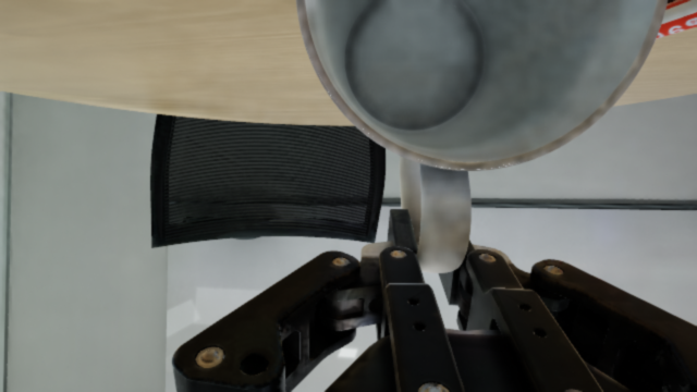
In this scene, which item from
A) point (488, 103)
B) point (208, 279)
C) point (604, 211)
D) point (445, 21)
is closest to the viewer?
point (488, 103)

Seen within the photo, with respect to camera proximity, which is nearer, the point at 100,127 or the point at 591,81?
the point at 591,81

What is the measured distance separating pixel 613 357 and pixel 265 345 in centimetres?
9.0

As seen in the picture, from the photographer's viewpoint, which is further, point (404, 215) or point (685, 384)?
point (404, 215)

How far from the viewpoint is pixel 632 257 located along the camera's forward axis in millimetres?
1156

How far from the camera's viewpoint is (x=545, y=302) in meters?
0.116

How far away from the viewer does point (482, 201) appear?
48.51 inches

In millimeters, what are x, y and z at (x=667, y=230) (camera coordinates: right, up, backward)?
(920, -99, -1144)

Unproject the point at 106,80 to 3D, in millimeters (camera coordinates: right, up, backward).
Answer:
(-241, 116, -394)

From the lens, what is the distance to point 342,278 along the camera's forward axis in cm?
11.3

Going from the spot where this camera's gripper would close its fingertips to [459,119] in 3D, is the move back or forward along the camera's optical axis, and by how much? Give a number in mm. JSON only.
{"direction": "forward", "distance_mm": 27}

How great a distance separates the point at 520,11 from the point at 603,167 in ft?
4.044

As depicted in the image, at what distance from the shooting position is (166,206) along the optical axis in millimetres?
727

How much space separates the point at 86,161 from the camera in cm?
143.7

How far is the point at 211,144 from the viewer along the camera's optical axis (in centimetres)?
73.7

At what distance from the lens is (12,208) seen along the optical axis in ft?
4.858

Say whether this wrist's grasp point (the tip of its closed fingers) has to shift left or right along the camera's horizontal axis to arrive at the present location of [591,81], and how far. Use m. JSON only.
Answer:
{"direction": "right", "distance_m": 0.037}

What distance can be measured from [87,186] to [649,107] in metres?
1.865

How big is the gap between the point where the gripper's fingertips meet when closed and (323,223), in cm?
69.7

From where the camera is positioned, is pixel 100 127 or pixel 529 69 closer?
pixel 529 69

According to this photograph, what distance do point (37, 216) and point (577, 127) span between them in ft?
5.986

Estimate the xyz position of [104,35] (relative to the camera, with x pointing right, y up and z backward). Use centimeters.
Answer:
(-17.6, 11.5, -28.5)

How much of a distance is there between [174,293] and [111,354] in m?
0.340

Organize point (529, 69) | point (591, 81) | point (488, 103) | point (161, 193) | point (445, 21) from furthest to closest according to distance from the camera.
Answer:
point (161, 193) > point (445, 21) > point (488, 103) > point (529, 69) > point (591, 81)

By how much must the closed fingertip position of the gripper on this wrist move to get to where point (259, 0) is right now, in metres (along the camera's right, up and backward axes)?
(-0.082, 0.129, -0.061)

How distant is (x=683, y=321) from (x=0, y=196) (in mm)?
1948

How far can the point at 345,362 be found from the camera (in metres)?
1.277
